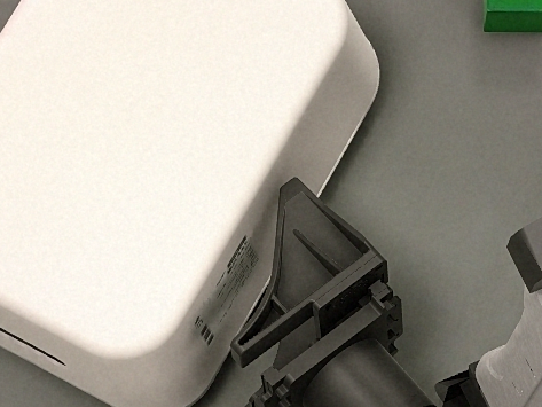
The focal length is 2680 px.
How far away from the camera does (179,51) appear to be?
157.0cm

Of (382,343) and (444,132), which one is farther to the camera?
(444,132)

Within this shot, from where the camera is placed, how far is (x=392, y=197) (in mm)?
1647

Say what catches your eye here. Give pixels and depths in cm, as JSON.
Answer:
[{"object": "green cube", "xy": [509, 10], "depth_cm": 163.9}, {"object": "white plastic bin", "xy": [173, 156], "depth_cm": 154.8}]

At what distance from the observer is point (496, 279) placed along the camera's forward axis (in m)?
1.632

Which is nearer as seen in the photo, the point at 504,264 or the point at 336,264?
the point at 336,264

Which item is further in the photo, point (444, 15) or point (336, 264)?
point (444, 15)

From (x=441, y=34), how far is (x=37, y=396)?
1.107ft

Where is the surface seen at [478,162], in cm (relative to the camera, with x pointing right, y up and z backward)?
(12.8, 2.5, -165.2)

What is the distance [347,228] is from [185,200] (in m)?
0.095

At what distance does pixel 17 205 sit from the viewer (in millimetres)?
1548

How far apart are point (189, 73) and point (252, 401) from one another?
7.66 inches

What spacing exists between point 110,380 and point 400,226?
21.4cm

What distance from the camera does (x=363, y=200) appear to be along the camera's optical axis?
5.404 feet

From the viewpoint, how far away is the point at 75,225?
1.540 m

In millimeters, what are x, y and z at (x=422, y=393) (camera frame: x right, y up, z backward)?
(86, -108, -1519)

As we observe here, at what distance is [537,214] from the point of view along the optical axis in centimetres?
164.2

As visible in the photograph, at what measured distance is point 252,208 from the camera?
154.7 centimetres
